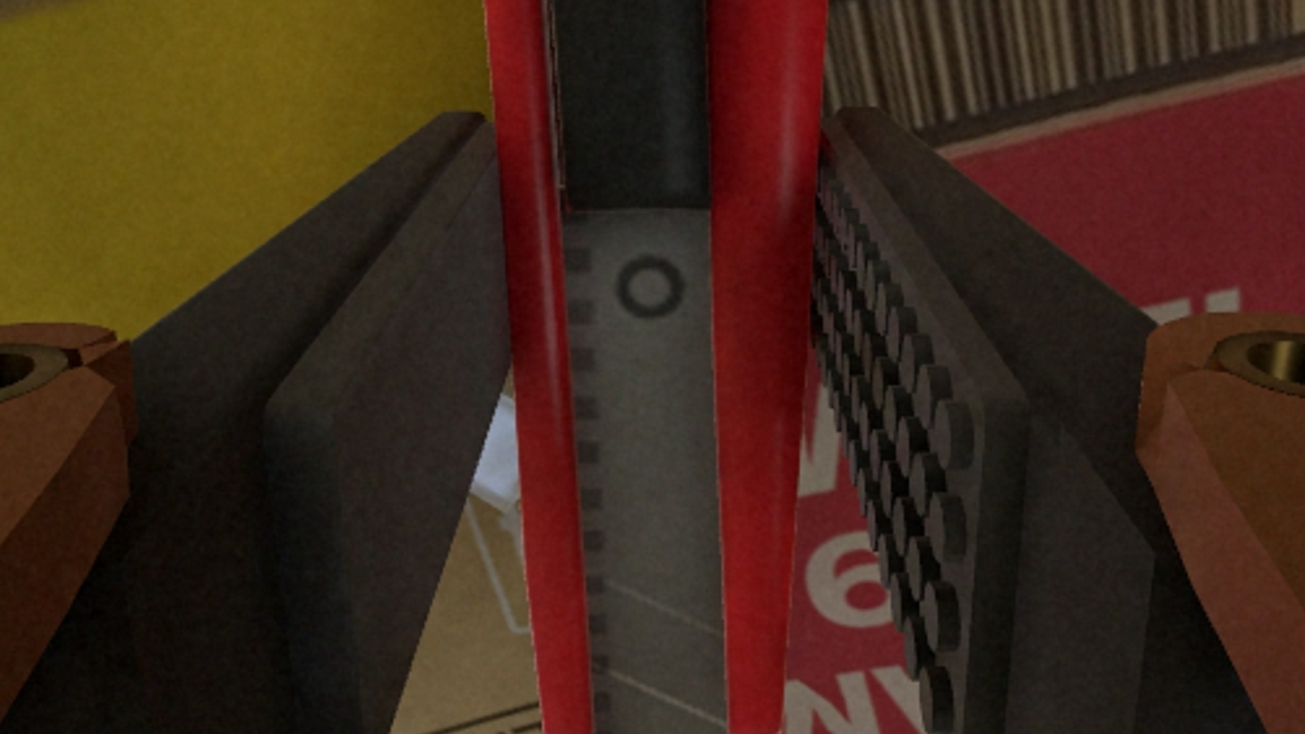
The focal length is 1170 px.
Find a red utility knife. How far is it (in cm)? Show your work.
Position in the image: (665, 97)
Endpoints: (502, 226), (814, 226)
Size in pixels = 814 - 502 = 312 px
Real size ≈ 2.6 cm
Distance = focal length × real size / size in pixels = 1170 × 2.6 / 312 = 9.8 cm
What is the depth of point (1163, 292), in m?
0.160
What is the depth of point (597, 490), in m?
0.110
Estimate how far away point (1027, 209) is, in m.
0.156
